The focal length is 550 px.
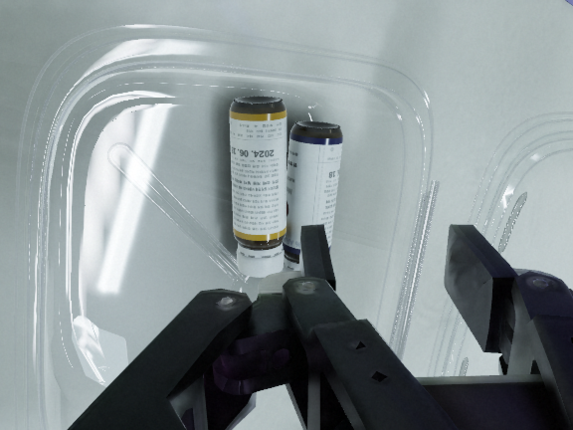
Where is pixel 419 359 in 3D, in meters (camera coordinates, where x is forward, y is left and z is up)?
(0.360, -0.087, -0.095)

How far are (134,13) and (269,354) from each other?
0.150m

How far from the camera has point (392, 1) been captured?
0.263m

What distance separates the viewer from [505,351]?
13.2 centimetres

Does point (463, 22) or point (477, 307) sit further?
point (463, 22)

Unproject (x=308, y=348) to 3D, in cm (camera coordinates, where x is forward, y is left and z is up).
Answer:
(10.5, -0.4, -2.6)

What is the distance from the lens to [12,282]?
0.216m

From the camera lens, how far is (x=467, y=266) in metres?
0.149

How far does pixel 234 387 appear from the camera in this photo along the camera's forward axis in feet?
0.390

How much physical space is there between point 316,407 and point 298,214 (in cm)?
14.9

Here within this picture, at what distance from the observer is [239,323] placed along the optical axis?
113mm

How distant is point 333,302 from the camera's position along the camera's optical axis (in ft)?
0.385

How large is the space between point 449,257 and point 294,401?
6.7 centimetres

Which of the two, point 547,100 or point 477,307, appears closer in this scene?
point 477,307

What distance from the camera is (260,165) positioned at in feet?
0.741

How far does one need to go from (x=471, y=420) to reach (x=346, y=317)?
1.24 inches

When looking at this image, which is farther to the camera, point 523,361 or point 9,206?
point 9,206
